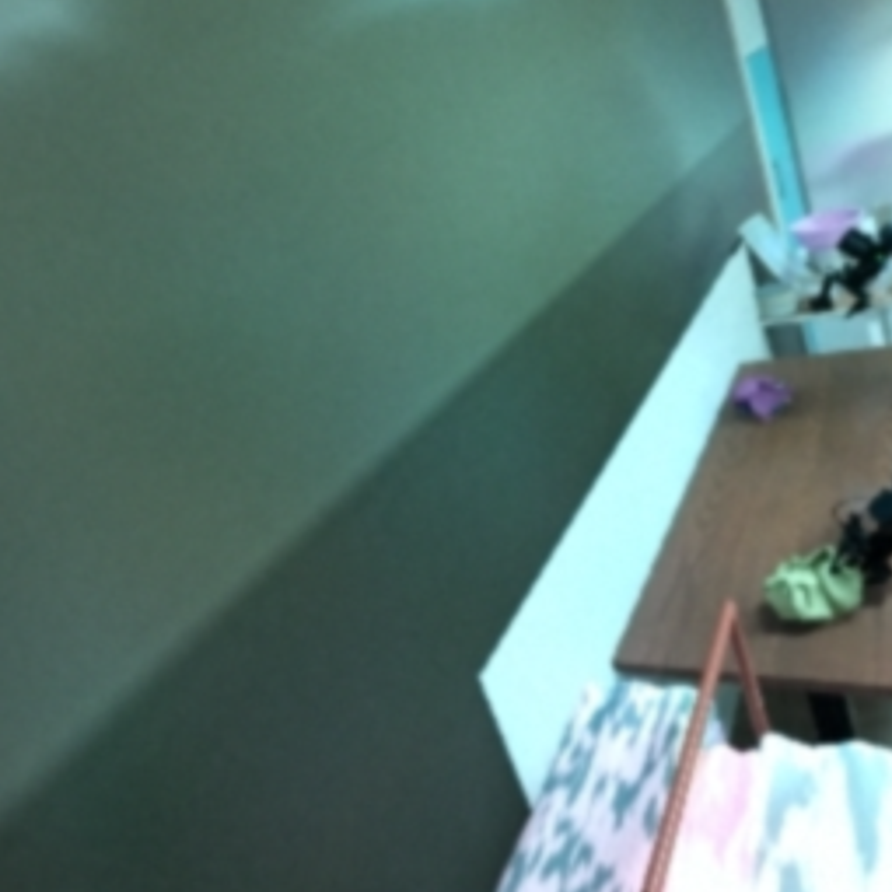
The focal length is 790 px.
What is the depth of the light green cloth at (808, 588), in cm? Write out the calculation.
Physical span ≈ 19.5 cm
Edge pixels: (766, 600), (859, 574)
Span in the image = √((859 − 766)² + (600 − 574)²) = 97 px
Distance = focal length × physical span / span in the image = 790 × 19.5 / 97 = 158.8 cm
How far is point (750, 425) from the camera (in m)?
2.553
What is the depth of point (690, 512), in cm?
219.3
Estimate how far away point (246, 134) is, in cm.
105.7
